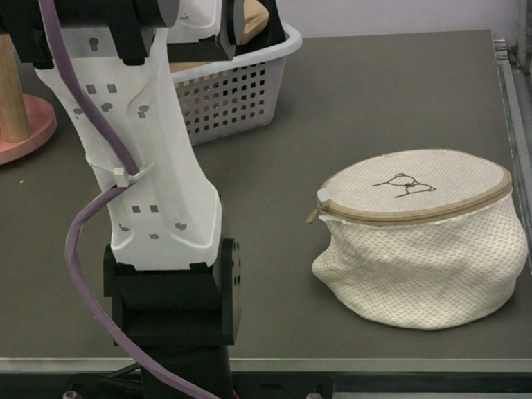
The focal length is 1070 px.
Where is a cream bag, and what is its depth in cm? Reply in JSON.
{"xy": [381, 214], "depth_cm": 82.0}
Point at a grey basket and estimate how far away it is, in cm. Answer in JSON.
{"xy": [279, 53], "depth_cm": 113.7}
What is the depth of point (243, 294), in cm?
92.0
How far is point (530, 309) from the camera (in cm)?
86.1
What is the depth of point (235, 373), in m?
0.847
